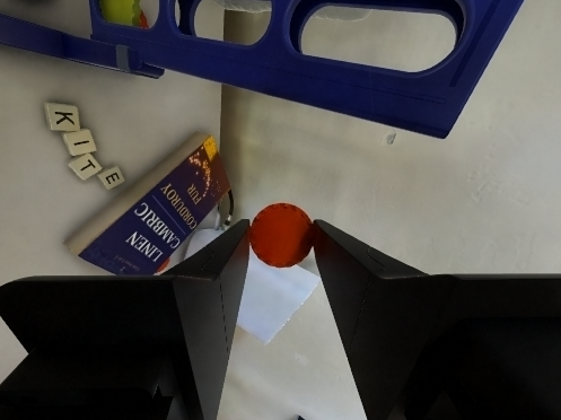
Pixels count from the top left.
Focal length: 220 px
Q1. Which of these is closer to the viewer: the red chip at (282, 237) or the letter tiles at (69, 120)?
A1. the red chip

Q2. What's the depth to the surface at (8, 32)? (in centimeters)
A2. 12.7 centimetres

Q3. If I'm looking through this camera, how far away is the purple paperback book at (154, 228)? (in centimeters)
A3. 25.8 centimetres

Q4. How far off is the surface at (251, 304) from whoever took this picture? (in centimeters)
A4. 31.0 centimetres

